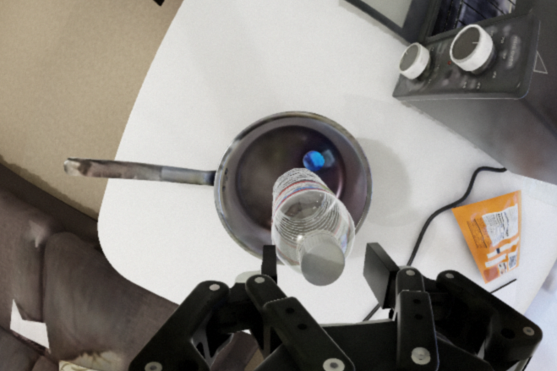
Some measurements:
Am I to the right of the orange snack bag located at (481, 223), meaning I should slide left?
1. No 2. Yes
1
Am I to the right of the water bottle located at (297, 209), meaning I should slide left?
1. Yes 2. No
1
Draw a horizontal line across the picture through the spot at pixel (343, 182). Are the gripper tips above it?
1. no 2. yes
1
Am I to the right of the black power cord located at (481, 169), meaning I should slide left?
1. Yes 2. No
2
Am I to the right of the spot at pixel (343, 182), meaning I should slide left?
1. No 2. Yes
1
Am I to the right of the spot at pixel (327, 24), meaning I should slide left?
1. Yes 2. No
2
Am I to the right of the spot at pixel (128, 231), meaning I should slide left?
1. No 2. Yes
2
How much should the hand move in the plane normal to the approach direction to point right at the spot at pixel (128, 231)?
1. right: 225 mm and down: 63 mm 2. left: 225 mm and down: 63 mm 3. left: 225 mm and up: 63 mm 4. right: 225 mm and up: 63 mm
2
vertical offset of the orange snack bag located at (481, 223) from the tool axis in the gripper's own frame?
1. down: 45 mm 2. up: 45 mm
1
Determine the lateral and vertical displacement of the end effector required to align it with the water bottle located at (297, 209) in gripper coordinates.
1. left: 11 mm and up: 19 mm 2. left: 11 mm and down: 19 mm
1
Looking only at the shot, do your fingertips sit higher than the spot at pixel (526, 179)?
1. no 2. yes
1
